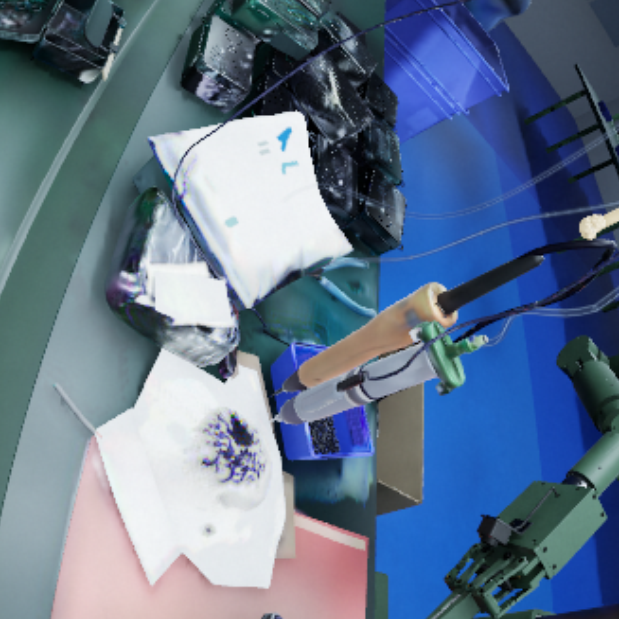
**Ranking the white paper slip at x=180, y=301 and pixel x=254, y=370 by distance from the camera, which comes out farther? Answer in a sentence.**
Comparing the white paper slip at x=180, y=301 with pixel x=254, y=370, the object at greater depth is pixel x=254, y=370.

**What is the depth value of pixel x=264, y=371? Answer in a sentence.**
From the viewpoint of this photo, pixel x=264, y=371 is 0.625 metres away.

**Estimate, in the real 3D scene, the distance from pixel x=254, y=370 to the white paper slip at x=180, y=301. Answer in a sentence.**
Between pixel x=254, y=370 and the white paper slip at x=180, y=301, the distance is 0.133 metres.

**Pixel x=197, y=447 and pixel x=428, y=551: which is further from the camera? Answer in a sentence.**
When pixel x=197, y=447 and pixel x=428, y=551 are compared by camera distance, the farther is pixel x=428, y=551.

